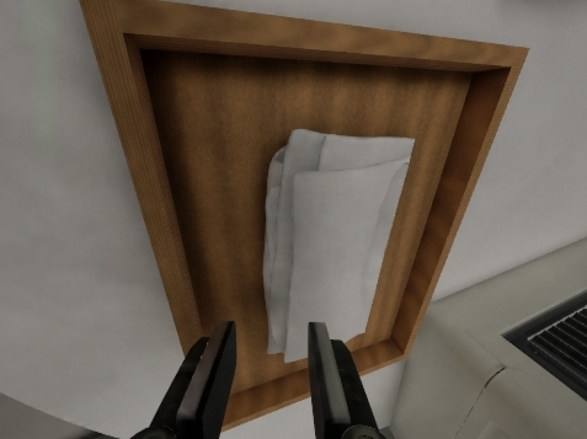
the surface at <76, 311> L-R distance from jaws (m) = left 0.103
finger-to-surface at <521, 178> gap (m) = 0.249
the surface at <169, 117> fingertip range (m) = 0.099
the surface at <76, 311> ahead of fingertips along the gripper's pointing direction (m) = 0.025
